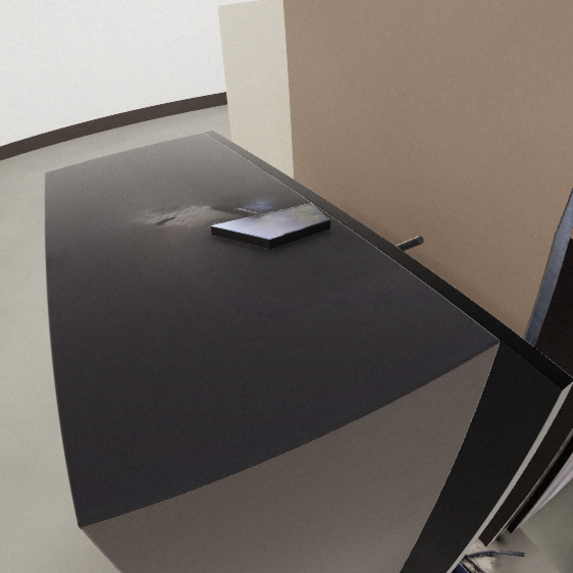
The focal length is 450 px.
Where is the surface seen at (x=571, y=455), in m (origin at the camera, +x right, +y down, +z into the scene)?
(0.351, 0.206, 0.455)

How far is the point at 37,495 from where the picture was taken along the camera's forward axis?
0.675m

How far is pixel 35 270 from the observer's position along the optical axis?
1323 mm

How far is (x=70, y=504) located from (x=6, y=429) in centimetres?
26.0

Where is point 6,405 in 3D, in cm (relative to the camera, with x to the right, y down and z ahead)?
(-61.8, 26.9, 85.1)

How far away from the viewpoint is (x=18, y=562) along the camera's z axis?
22.05 inches

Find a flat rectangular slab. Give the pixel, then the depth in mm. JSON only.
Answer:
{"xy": [303, 222], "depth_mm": 294}

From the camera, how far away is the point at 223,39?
1.124 metres

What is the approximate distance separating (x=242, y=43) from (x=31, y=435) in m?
1.042

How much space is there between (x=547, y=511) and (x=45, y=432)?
950 millimetres

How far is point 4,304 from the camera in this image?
1172 millimetres

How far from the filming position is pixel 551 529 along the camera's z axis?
1.927 feet

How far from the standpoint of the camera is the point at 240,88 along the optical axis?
113.7cm

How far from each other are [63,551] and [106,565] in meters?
0.083

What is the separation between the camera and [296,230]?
0.286 metres
